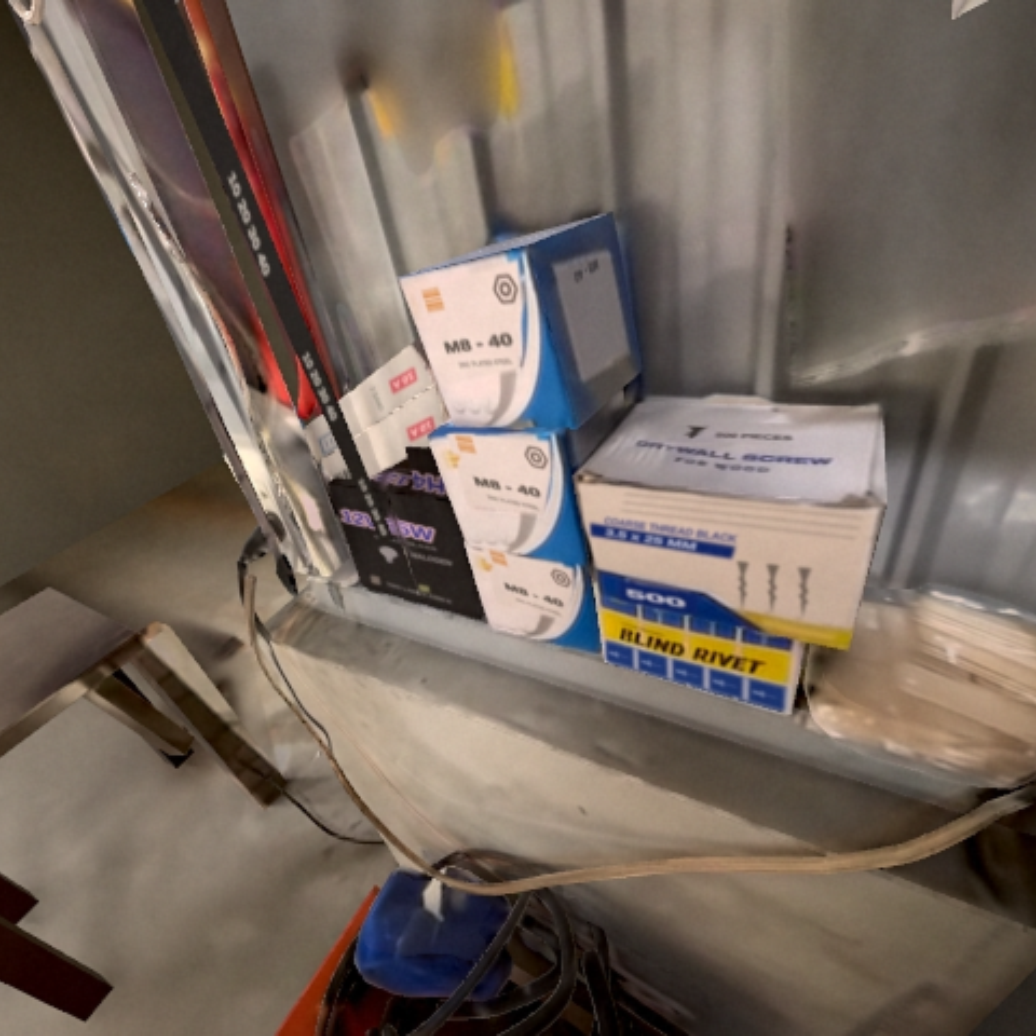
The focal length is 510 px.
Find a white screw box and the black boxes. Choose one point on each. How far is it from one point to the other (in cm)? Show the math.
White screw box: pixel (711, 499), depth ≈ 21.4 cm
Black boxes: pixel (419, 534), depth ≈ 35.5 cm
Offset across the image ≈ 14.8 cm
Depth offset = 35.5 - 21.4 = 14.1 cm
Total distance = sqrt(offset across the image^2 + depth offset^2) = sqrt(14.8^2 + 14.1^2) = 20.4 cm
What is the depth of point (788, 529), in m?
0.205
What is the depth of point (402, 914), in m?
0.456
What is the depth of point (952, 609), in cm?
26.9
